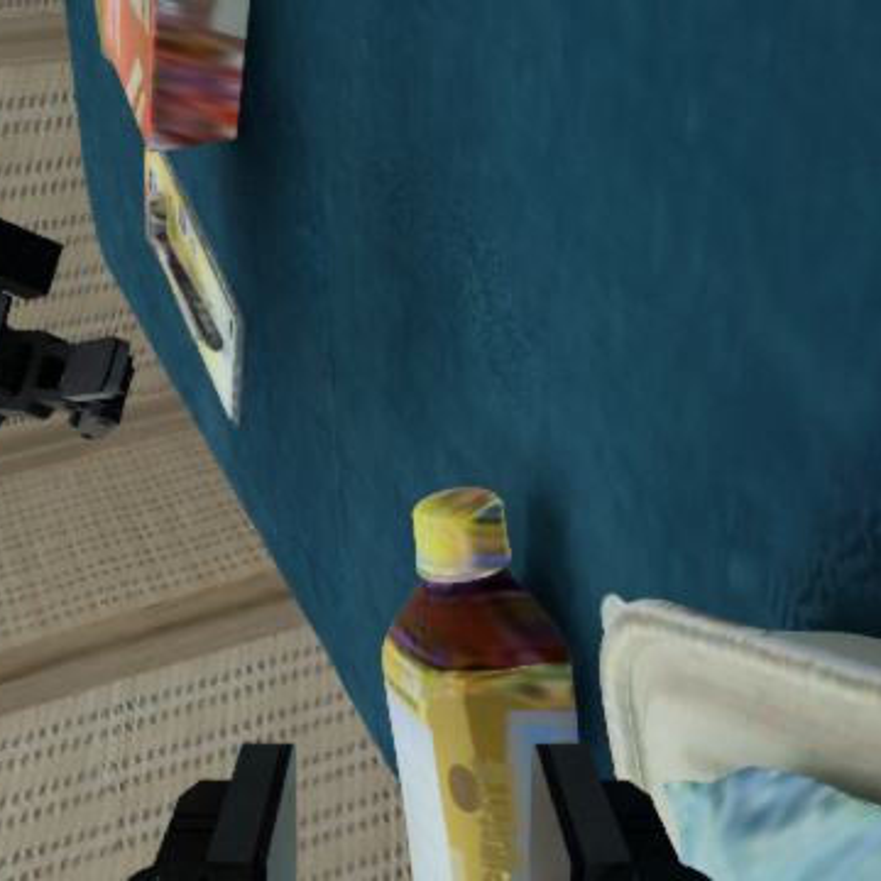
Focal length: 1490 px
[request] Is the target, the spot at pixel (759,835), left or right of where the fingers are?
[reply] right
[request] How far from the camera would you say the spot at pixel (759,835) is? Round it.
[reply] 12 inches
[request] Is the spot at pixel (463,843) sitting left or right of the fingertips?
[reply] right
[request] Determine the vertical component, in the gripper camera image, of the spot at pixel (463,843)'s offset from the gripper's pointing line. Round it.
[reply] down: 6 inches
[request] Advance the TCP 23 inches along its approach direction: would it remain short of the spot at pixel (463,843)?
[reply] no
